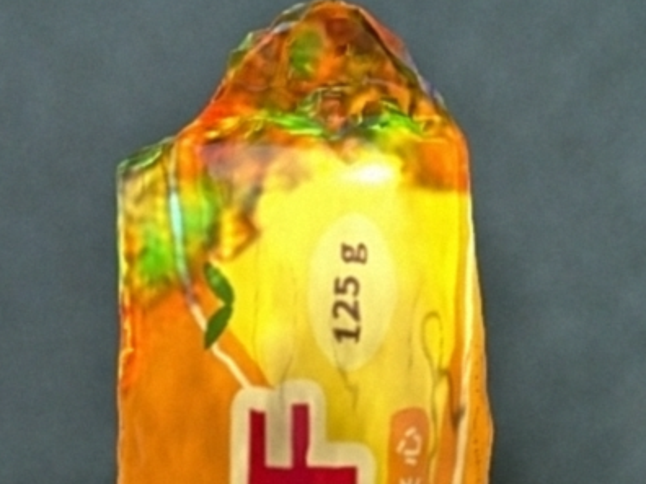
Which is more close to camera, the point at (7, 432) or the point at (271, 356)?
the point at (271, 356)
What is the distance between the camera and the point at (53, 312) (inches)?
6.3 inches
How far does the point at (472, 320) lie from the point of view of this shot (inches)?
4.1 inches
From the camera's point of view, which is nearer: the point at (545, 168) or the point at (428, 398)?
the point at (428, 398)
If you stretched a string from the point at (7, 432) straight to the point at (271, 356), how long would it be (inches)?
3.5 inches
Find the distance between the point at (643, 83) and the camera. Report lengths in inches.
6.2 inches
